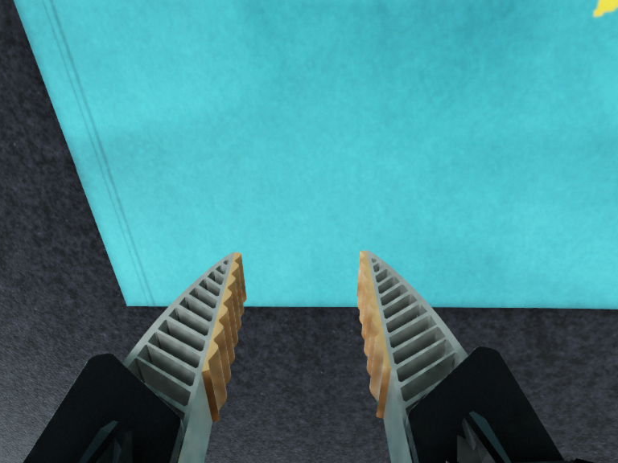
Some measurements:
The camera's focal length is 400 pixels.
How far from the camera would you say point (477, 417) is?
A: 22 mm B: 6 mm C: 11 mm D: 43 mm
D
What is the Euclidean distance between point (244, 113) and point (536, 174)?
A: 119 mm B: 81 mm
A
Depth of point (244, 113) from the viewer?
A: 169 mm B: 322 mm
A
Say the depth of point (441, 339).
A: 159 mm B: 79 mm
B
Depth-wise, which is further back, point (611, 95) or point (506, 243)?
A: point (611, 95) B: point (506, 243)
B
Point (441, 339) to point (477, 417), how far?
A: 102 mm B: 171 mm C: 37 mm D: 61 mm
C
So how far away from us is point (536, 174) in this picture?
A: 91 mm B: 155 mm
B
